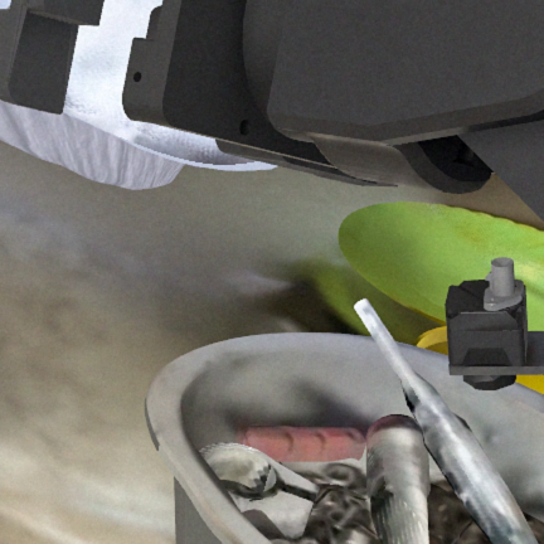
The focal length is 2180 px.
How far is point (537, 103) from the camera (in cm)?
45.1
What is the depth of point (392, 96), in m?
0.474
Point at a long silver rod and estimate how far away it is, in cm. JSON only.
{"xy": [474, 493], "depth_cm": 83.1}
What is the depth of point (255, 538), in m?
0.746
